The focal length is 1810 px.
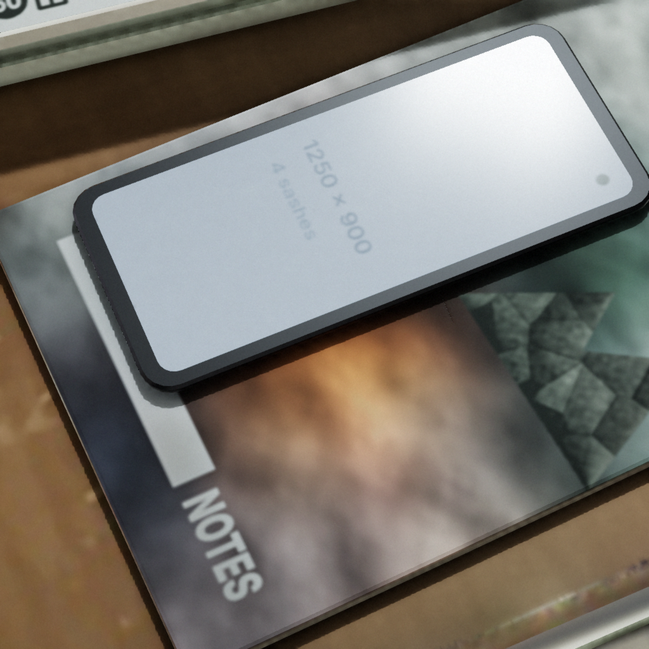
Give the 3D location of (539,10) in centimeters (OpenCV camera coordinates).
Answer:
(7.7, -11.3, 65.2)

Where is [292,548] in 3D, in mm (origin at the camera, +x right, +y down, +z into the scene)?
(-10, 69, 558)

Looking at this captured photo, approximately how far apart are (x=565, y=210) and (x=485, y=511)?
109 millimetres

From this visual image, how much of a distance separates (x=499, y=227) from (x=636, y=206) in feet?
0.153

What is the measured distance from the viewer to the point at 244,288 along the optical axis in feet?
1.948

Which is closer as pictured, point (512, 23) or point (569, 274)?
point (569, 274)

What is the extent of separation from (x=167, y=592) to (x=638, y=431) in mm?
156

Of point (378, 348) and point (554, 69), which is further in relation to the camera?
point (554, 69)

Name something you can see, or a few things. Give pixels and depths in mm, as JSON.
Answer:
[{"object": "smartphone", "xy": [284, 267], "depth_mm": 597}]

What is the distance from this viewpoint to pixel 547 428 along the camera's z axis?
0.574 m

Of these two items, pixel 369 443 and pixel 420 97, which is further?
pixel 420 97

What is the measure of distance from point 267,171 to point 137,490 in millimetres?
120

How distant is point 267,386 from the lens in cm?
58.4

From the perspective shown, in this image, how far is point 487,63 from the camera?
63.4cm

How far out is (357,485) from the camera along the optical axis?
567 mm

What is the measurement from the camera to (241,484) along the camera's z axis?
1.863ft

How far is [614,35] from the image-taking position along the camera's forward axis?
64.6cm

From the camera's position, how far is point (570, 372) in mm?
584
